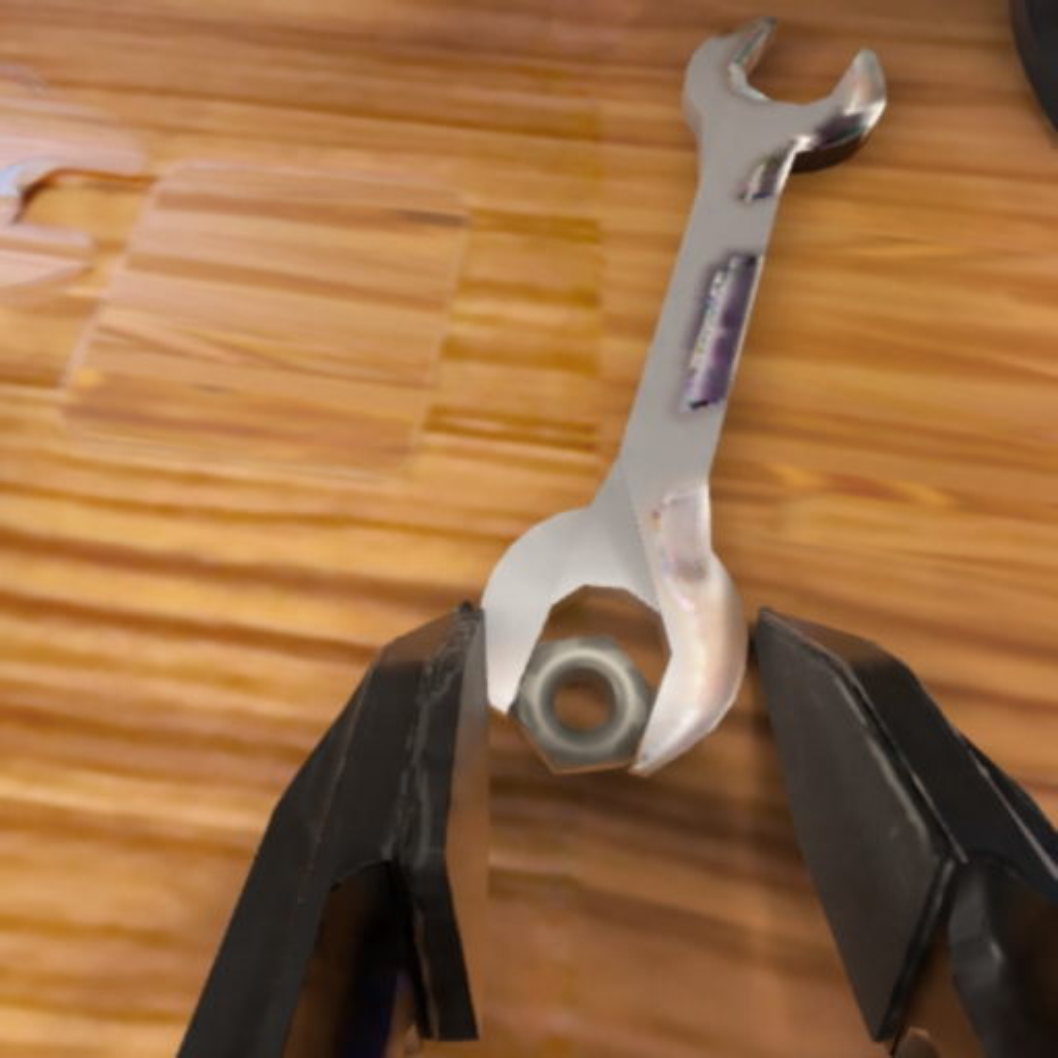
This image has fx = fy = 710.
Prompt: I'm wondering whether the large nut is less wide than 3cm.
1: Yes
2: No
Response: 1

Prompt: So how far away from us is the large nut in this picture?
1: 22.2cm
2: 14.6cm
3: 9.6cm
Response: 3

